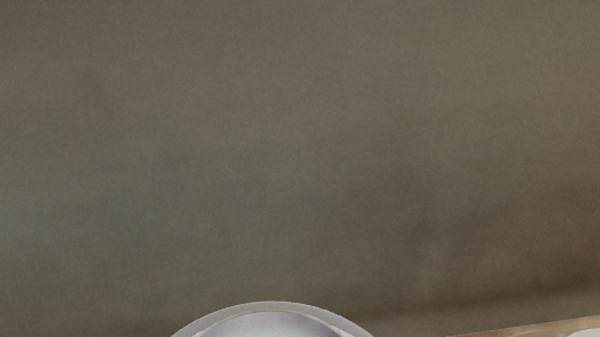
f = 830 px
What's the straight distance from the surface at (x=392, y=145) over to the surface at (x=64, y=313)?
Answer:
13.5 cm.
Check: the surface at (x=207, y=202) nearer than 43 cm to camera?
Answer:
Yes.
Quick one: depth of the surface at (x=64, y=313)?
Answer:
27.9 cm.
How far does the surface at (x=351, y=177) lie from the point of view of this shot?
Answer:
22.4 cm.
